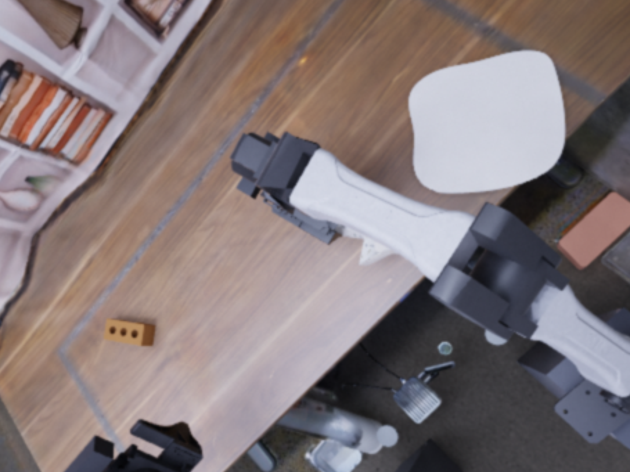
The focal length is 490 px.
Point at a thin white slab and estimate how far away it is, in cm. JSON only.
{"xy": [459, 140], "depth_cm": 80.2}
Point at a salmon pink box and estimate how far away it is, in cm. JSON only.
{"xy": [596, 240], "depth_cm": 139.4}
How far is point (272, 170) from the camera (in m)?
0.536
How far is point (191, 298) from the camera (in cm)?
99.5
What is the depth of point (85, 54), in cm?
88.9
